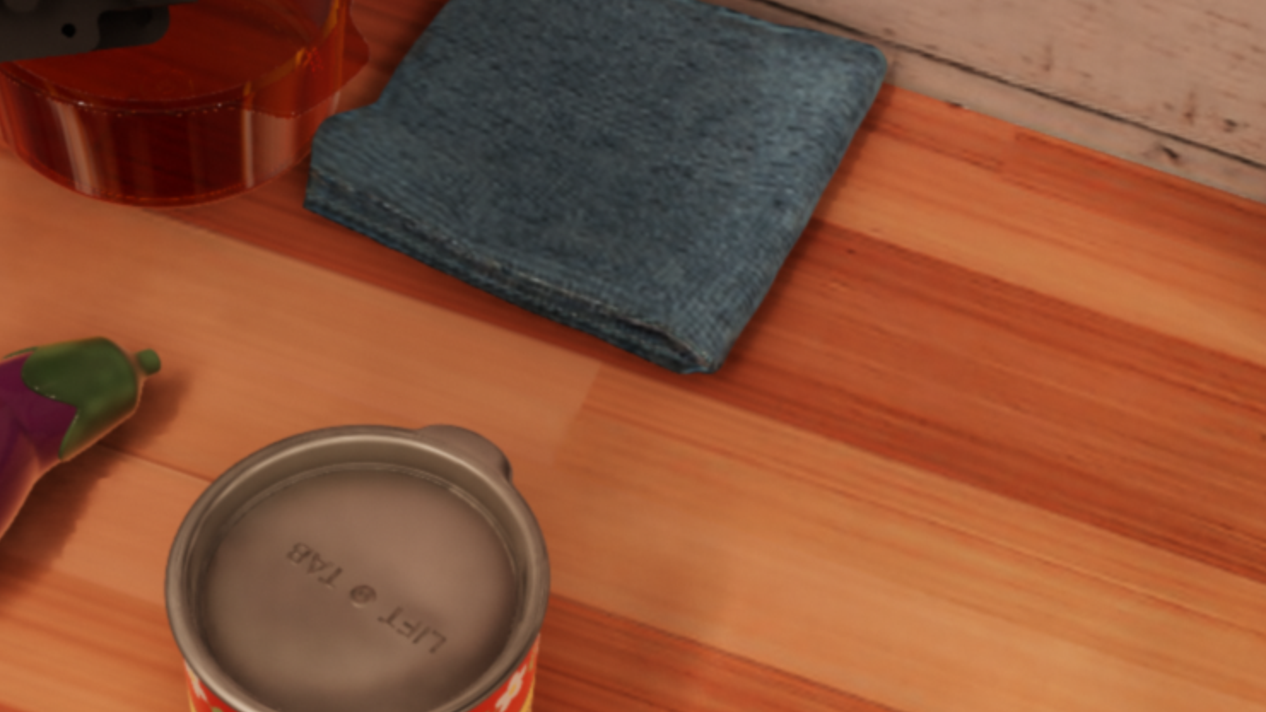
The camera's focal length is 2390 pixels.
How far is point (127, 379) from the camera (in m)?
0.477
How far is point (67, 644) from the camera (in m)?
0.460
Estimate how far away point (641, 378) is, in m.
0.524
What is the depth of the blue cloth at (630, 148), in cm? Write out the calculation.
Real size ≈ 10.2 cm
Edge pixels: (405, 54), (807, 223)
Size in the image = sqrt((807 - 405)^2 + (223 - 54)^2) = 436 px
Depth = focal length * real size / size in the image = 2390 * 10.2 / 436 = 55.9 cm
